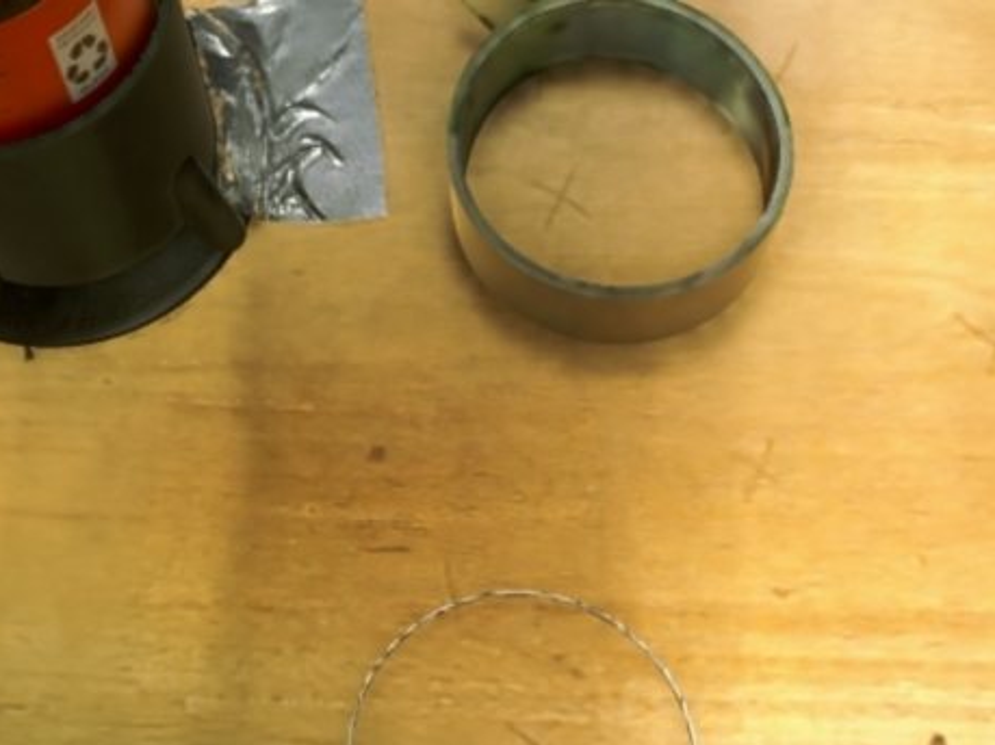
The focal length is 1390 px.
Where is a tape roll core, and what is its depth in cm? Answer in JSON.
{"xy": [566, 22], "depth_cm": 35.0}
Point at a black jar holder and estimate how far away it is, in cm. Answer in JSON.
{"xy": [141, 170], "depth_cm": 32.0}
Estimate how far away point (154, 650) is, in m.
0.329
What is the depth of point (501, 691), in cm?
32.1
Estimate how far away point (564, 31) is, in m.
0.353
